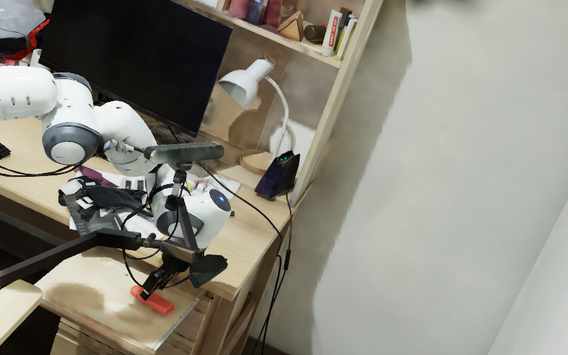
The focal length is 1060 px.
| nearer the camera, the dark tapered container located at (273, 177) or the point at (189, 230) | The point at (189, 230) |
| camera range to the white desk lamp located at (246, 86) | 3.16 m |
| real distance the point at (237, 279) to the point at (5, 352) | 1.03 m |
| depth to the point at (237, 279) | 2.79 m |
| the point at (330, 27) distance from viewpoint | 3.03 m |
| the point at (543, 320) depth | 2.73 m |
